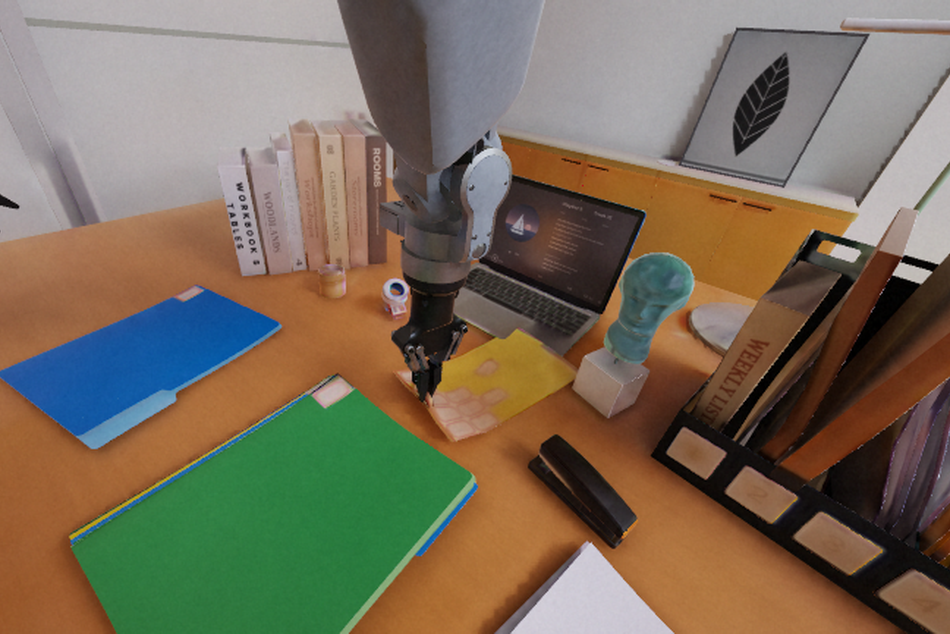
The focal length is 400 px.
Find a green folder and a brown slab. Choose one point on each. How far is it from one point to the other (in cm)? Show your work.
Green folder: pixel (280, 536), depth: about 38.2 cm
Brown slab: pixel (840, 332), depth: about 34.8 cm
Difference in the image plane: about 54.4 cm
Depth difference = 38.2 - 34.8 = 3.4 cm
Distance = sqrt(difference in the image plane^2 + depth difference^2) = sqrt(54.4^2 + 3.4^2) = 54.5 cm
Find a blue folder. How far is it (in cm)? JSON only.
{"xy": [175, 336], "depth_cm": 64.4}
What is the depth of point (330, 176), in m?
0.758
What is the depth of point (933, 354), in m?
0.295
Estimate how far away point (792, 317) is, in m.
0.395
